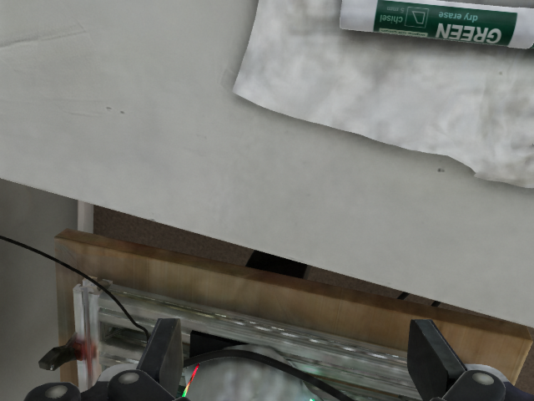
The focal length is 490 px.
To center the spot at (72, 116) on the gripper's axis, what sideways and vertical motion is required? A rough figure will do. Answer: Left: 14 centimeters, up: 7 centimeters.
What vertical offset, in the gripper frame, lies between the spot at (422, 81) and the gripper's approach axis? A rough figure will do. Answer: Up: 9 centimeters.
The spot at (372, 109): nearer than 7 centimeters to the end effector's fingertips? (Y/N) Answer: N.
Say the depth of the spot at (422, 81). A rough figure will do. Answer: 25 centimeters.
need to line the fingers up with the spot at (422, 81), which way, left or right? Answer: Right.
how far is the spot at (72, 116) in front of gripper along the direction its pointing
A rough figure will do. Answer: 15 centimeters.
